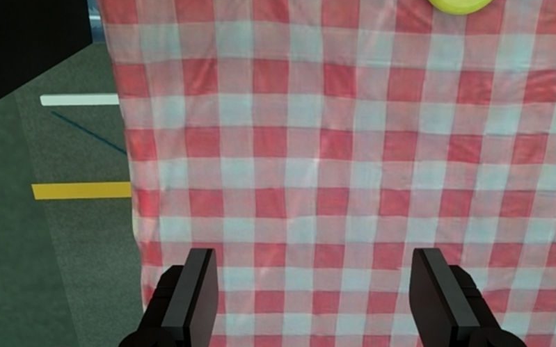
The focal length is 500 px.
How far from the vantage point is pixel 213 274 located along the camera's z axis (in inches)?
5.81

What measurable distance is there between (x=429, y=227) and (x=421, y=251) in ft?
1.227

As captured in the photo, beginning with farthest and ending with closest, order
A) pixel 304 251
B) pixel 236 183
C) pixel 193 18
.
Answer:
1. pixel 304 251
2. pixel 236 183
3. pixel 193 18

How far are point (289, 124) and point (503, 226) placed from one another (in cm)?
24.5

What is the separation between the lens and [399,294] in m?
0.535

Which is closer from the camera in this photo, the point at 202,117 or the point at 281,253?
the point at 202,117

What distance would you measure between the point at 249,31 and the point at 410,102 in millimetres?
155

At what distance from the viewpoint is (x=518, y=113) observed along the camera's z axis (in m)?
0.446

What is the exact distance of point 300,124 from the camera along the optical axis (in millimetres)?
450

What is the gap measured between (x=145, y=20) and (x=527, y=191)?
15.29 inches

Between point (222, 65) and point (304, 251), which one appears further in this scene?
point (304, 251)

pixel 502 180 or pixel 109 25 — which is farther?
pixel 502 180

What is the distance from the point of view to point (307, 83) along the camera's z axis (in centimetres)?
43.1

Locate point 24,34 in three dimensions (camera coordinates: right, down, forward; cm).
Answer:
(-27.4, -15.1, 54.6)

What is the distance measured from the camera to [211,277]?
0.477ft

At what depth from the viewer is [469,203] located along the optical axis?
48.9cm

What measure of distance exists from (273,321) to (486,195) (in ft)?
0.853

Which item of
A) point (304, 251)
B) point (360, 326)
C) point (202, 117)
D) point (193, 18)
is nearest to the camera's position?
point (193, 18)

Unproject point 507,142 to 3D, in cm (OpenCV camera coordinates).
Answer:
(21.4, -2.9, 45.9)

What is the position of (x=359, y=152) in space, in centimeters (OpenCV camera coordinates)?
(7.6, -1.9, 46.1)

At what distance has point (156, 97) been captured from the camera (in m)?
0.437

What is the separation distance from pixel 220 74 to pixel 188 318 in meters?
0.333

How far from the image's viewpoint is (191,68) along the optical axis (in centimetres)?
42.7
